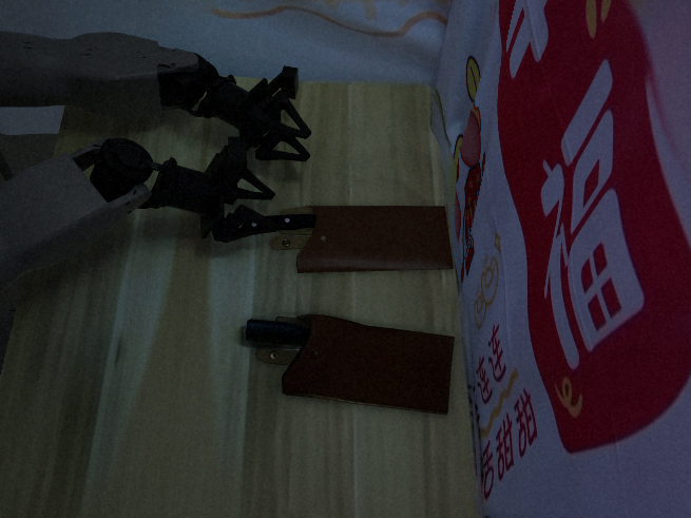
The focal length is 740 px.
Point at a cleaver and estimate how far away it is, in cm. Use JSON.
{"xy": [261, 331], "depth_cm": 98.1}
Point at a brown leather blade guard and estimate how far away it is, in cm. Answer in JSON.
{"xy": [426, 243], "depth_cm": 111.2}
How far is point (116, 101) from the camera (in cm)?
108.1
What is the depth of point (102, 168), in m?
0.913
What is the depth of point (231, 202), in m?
1.010
